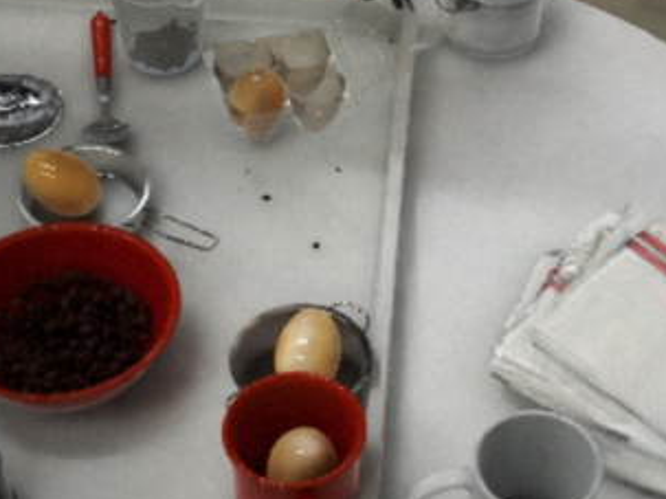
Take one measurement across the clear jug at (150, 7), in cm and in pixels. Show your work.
Actual size ≈ 7.4 cm
Opposite edges: (114, 6), (204, 10)
Size in the image = √((204 − 114)² + (10 − 6)²) = 90 px
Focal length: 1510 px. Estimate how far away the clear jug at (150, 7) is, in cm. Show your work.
Distance = focal length × actual size ÷ size in the image = 1510 × 7.4 ÷ 90 = 124.2 cm
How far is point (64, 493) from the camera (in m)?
1.00
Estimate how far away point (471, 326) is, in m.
1.14
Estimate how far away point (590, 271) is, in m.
1.08
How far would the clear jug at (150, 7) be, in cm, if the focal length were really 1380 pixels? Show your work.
Distance = focal length × actual size ÷ size in the image = 1380 × 7.4 ÷ 90 = 113.5 cm
